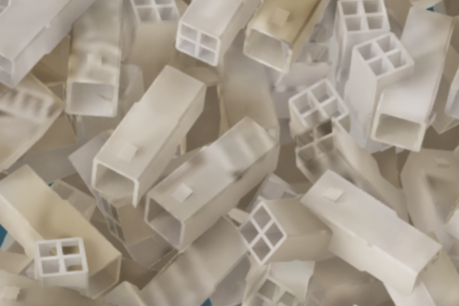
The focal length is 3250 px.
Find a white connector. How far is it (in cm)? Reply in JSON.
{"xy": [369, 237], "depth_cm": 59.6}
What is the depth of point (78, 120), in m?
0.624
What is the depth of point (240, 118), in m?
0.613
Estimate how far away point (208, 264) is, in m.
0.599
